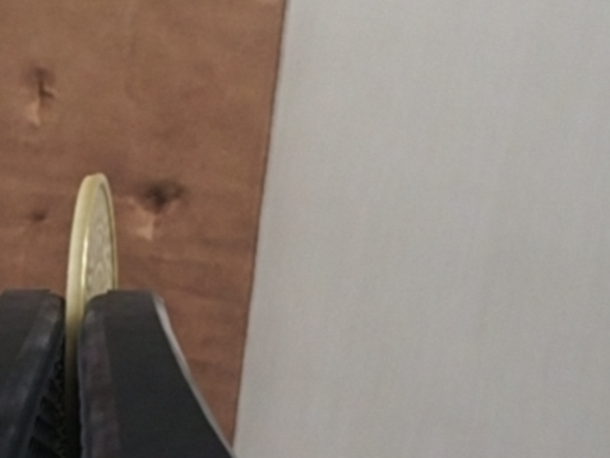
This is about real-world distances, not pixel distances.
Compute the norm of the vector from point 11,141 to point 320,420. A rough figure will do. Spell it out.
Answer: Fourteen centimetres
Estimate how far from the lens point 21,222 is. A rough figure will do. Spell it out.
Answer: Eighteen centimetres
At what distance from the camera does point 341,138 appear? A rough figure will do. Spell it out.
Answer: Twenty-nine centimetres
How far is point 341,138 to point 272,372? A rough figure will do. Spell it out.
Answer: Six centimetres
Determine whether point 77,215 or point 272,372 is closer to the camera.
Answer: Point 77,215
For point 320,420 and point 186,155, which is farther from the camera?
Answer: Point 320,420
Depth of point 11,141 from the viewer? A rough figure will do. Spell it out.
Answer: Eighteen centimetres
